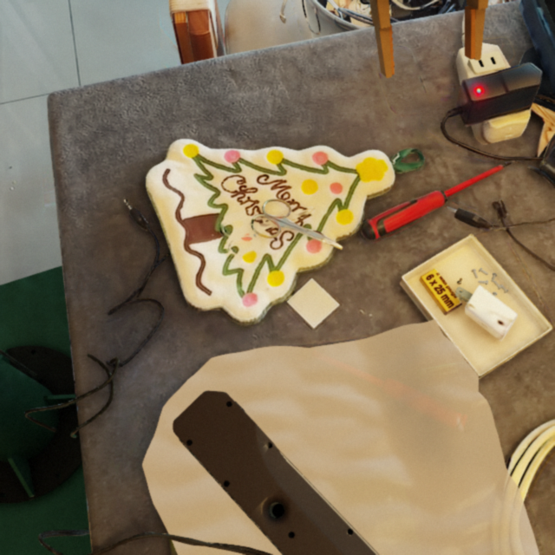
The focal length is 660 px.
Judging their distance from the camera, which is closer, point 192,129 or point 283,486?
point 283,486

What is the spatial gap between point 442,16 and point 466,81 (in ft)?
0.533

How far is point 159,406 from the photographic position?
57.2 centimetres

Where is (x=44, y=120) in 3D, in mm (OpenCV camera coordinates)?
(-560, -379, 1586)

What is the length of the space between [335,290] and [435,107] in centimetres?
22.9

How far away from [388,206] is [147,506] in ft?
1.140

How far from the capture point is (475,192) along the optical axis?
640mm

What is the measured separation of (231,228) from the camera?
624 millimetres

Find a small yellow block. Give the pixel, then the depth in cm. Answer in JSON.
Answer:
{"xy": [441, 288], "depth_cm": 59.3}

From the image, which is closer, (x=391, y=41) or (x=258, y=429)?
(x=391, y=41)

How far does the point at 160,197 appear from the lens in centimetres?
62.8

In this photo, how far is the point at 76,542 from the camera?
992mm

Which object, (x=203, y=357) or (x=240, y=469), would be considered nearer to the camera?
(x=240, y=469)

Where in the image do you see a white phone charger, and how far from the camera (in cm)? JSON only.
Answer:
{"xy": [501, 321], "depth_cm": 55.0}

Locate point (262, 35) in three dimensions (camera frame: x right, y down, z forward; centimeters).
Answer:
(-2.5, -39.6, 108.2)

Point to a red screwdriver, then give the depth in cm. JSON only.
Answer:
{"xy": [388, 217], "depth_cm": 61.3}

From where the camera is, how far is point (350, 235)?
2.048 feet

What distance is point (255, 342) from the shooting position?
590mm

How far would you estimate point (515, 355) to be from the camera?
0.572 metres

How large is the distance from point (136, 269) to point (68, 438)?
0.532 m

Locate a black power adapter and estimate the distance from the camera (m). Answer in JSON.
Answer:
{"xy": [485, 103], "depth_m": 0.599}
